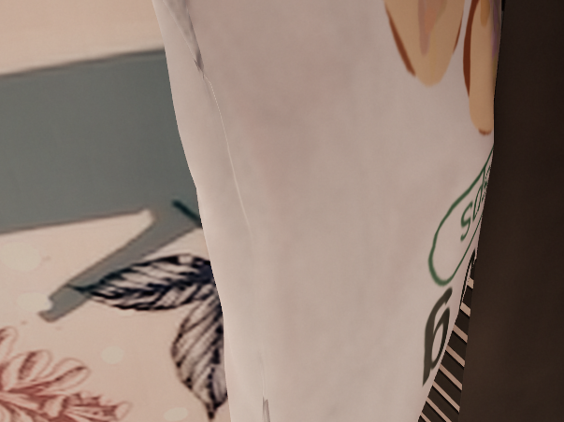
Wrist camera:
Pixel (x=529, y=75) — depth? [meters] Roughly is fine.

0.13 meters

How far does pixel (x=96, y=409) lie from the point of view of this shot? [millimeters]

440 millimeters

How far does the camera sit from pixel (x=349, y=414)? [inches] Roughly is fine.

5 inches

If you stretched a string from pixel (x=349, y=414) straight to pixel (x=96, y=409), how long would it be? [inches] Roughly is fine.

14 inches

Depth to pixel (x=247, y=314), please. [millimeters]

92 millimeters

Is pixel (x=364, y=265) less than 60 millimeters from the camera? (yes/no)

No

